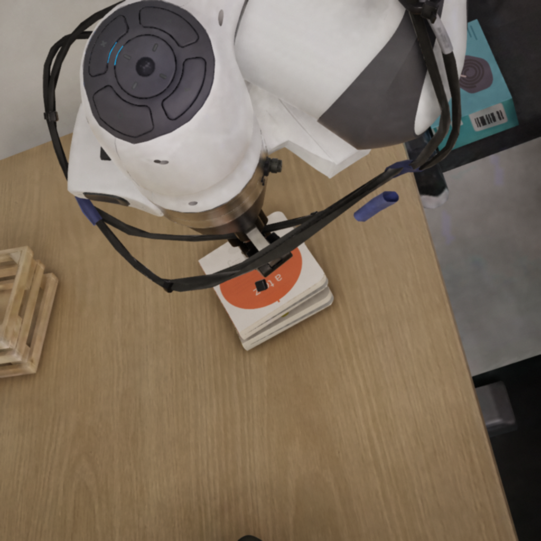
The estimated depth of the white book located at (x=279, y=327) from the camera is 85.9 cm.
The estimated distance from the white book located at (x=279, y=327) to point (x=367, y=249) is 10.7 cm.
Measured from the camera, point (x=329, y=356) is 83.3 cm away.
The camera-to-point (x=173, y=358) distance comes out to 89.4 cm.
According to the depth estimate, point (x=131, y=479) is 83.4 cm from the camera.
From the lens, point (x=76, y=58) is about 106.6 cm away.
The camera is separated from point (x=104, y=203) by 105.2 cm.
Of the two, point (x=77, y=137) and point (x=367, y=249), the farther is point (x=367, y=249).
